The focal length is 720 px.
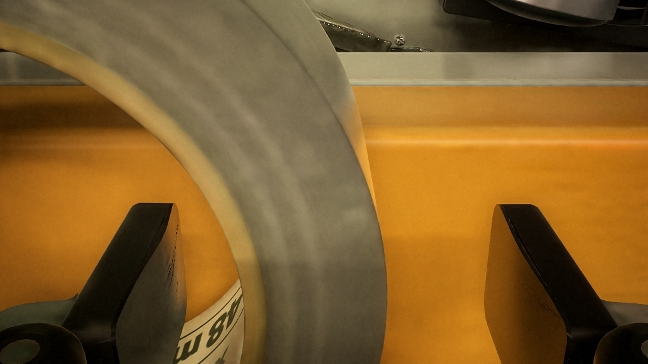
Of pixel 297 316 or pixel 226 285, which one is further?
pixel 226 285

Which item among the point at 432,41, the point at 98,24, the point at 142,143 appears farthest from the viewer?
the point at 432,41

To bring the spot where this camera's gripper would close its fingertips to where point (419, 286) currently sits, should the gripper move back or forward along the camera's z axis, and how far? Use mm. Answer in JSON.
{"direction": "forward", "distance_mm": 29}

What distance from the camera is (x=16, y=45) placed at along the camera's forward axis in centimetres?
8.4

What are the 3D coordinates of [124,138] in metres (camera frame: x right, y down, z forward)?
(-0.039, -0.009, 0.140)

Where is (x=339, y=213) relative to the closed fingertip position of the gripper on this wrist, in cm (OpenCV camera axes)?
(0.0, -0.7, -3.1)

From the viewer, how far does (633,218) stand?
146mm

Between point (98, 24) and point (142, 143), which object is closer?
point (98, 24)

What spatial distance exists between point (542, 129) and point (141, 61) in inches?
3.40

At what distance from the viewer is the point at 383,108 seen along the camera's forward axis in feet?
0.507

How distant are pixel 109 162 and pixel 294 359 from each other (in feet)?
0.206

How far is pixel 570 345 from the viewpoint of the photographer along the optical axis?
0.272 ft

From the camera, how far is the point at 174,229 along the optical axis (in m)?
0.114

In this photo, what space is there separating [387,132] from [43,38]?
7.3cm

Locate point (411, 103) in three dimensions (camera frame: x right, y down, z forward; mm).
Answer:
(19, -17, 158)

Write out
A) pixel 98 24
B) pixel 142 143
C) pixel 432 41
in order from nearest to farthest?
pixel 98 24
pixel 142 143
pixel 432 41

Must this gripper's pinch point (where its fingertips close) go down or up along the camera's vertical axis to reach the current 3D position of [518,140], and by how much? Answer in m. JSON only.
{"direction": "up", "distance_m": 0.019}

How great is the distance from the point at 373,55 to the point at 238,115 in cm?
12.0

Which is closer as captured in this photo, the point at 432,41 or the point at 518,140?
the point at 518,140

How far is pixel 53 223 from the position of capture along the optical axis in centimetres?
14.7

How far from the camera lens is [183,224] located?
14.7 cm

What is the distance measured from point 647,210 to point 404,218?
0.049 meters

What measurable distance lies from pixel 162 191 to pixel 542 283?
0.080 metres

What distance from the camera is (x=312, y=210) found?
0.092 metres

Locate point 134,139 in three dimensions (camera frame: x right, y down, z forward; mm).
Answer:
(-37, -8, 140)

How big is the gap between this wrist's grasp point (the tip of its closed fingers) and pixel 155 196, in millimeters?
42

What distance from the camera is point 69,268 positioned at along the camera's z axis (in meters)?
0.151
